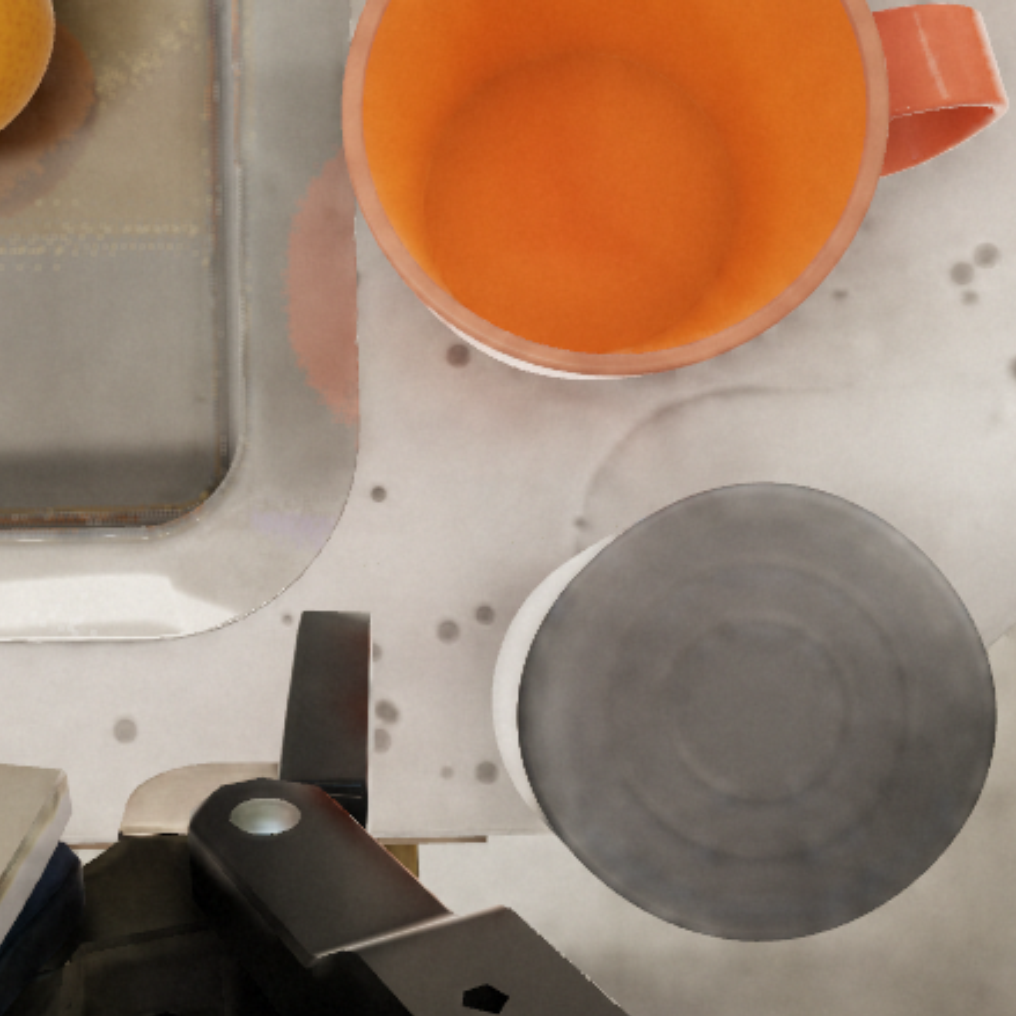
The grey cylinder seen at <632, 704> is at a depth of 6.3 inches.
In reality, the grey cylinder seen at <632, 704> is 1.7 inches wide.
